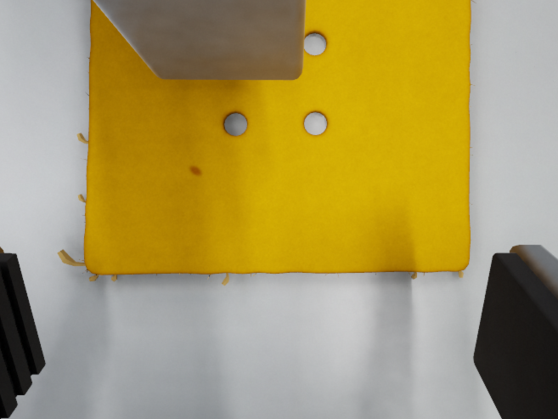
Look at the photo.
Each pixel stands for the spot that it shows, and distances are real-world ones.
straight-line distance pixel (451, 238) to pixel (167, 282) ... 0.072 metres
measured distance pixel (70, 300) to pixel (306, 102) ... 0.078 metres
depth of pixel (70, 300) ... 0.123 metres
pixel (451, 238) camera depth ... 0.116 metres
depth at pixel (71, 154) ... 0.124 metres
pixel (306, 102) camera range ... 0.119 metres
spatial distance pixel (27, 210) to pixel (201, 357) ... 0.059 metres
